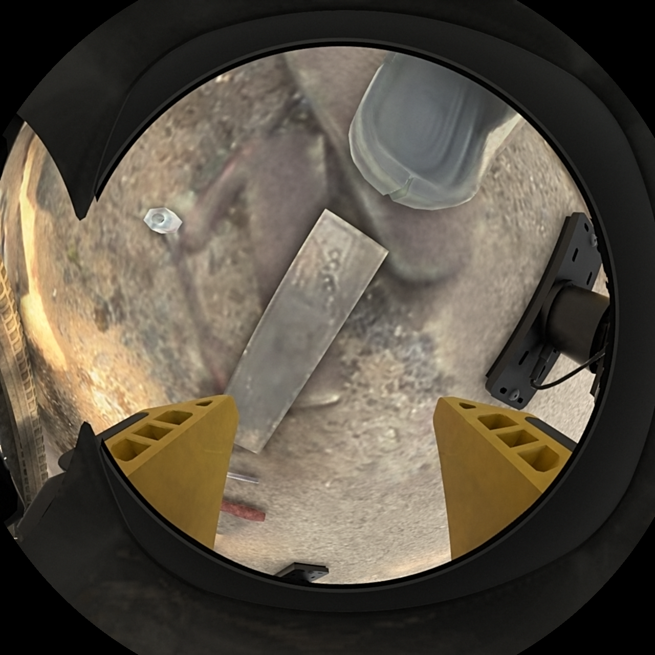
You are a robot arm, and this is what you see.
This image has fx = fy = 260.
What's the z-distance of point (458, 200) from the camera? Roughly is fine. Tell me briefly.
I'd estimate 11 centimeters.
Tell me the distance from the camera to the grey flat sharpening stone at (296, 311). Roughly is fine. Tell me briefly.
Close to 16 centimeters.
what's the real distance the small metal nut at (159, 226) to the red handled screwdriver at (253, 512)
Roughly is fine. Tell me briefly.
That's roughly 30 centimeters.
Say whether the small metal nut at (159, 226) sits closer to the lens than the red handled screwdriver at (253, 512) does. Write 1 for yes and 0 for no.
1
Depth order question: does point (397, 68) come after point (464, 450) going away from the camera? Write 1 for yes and 0 for no.
1
Need depth of point (523, 388) from the camera. Roughly is fine. Tell me briefly.
20 centimeters from the camera.
Give me the depth of point (195, 498). Roughly is fine. Tell me briefly.
It's roughly 6 centimeters from the lens.
What's the distance between the grey flat sharpening stone at (296, 311) and point (397, 68)? Roughly is fine. Tell me briefly.
Around 16 centimeters.
